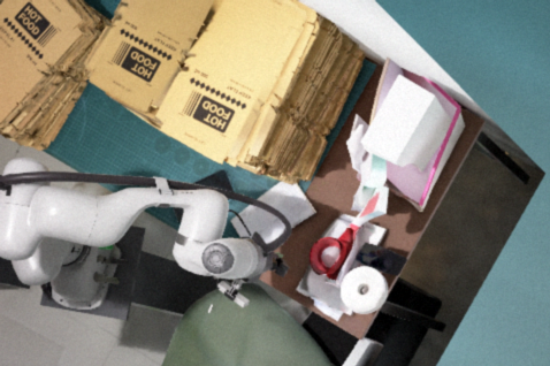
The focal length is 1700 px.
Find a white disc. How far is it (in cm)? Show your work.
Position in the image: (374, 294)
Edge pixels: (347, 273), (380, 306)
Size in pixels = √((380 - 347)² + (306 - 273)²) = 47 px
Actual size ≈ 11.6 cm
Depth = focal length · actual size / size in pixels = 1700 · 11.6 / 47 = 419.6 cm
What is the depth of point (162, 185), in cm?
370.5
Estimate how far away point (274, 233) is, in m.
4.17
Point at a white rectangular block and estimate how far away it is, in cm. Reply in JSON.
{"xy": [412, 127], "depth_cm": 378.1}
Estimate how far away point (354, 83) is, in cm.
417.6
